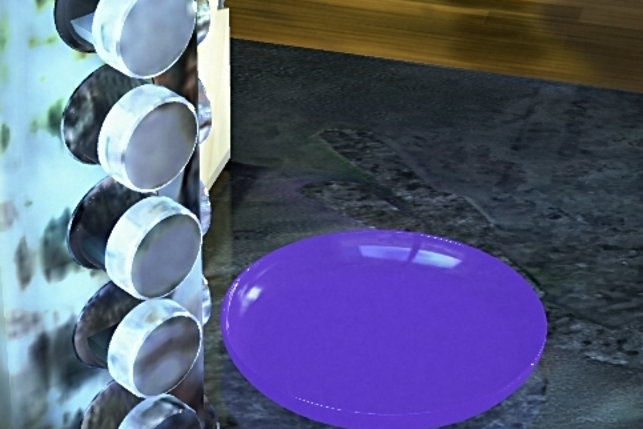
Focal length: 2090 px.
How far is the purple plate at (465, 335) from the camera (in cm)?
119.5
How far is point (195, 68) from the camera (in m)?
0.982
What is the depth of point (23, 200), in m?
0.931
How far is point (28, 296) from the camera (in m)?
0.957
